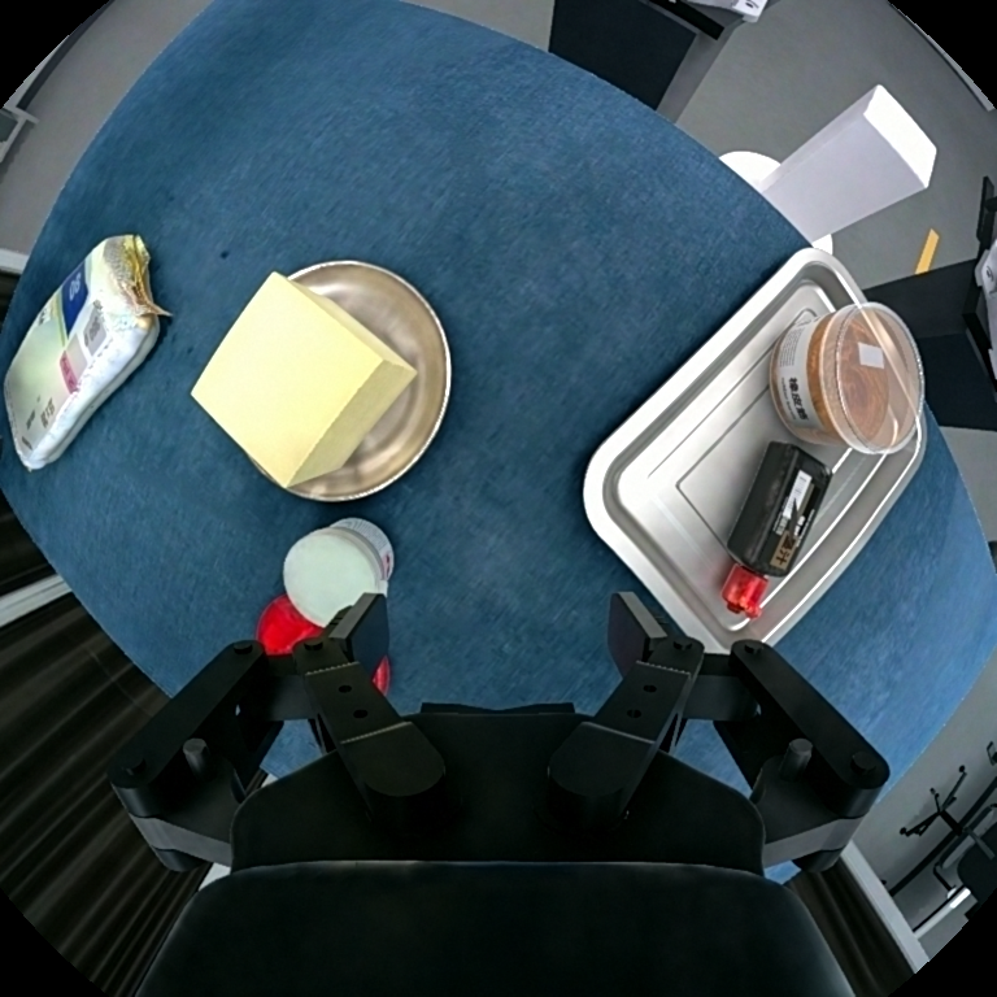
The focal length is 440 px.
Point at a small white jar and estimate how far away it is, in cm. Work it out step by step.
Location: (370, 531)
Endpoints: (343, 519), (393, 565)
Size in the image = sqrt((393 - 343)^2 + (565 - 519)^2) = 68 px
True size: about 3.9 cm
Distance = focal length * true size / size in the image = 440 * 3.9 / 68 = 25.2 cm
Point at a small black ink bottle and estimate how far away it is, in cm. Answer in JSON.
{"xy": [762, 532], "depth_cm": 21.3}
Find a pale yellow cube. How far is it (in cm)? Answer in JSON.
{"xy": [296, 384], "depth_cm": 16.6}
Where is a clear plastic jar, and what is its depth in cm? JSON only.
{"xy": [801, 338], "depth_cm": 19.4}
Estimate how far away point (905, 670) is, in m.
0.27
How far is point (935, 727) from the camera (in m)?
0.29
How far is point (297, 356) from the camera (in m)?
0.16
